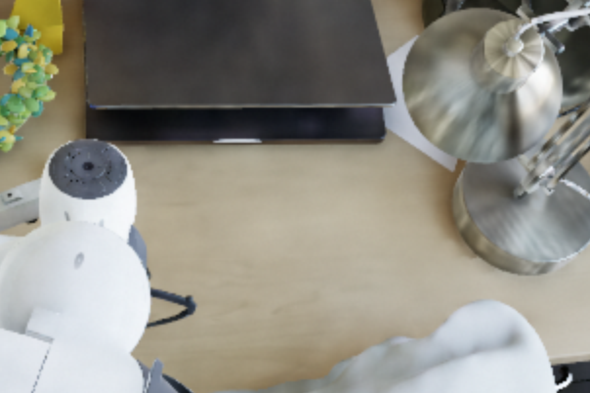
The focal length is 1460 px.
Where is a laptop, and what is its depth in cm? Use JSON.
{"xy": [165, 42], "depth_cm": 171.8}
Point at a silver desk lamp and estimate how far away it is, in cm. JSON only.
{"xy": [487, 90], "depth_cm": 126.2}
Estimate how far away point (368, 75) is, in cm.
169.2
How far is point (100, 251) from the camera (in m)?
0.944
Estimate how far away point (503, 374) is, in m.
1.379
